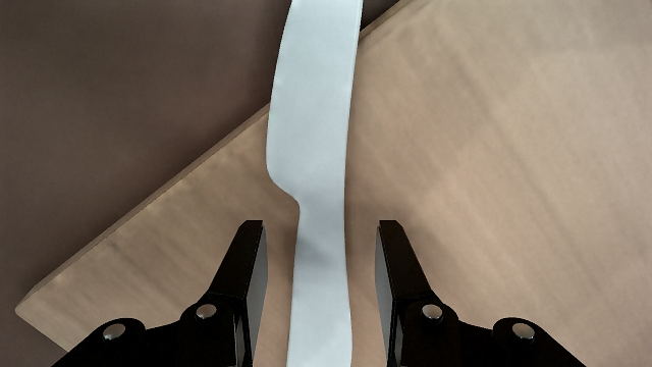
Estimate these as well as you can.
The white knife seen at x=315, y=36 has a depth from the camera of 129mm.
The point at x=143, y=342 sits 98mm from the camera.
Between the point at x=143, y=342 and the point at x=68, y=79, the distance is 99mm.
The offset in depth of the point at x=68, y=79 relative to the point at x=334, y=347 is -28mm.
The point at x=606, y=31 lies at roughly 132mm from the camera.
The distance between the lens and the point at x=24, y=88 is 153mm.
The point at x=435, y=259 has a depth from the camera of 166mm.
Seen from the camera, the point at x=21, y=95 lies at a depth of 154mm.
